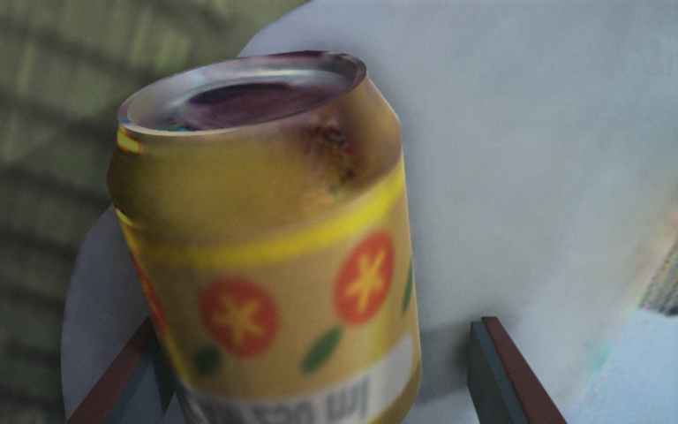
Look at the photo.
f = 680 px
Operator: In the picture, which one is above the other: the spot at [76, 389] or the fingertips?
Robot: The fingertips.
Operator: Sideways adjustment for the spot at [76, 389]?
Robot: 7.7 centimeters left.
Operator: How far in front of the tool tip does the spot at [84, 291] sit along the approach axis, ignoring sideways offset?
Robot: Around 0.5 centimeters.
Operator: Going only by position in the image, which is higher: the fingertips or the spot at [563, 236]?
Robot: The spot at [563, 236].
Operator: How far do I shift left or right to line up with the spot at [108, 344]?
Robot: 6.5 centimeters left.
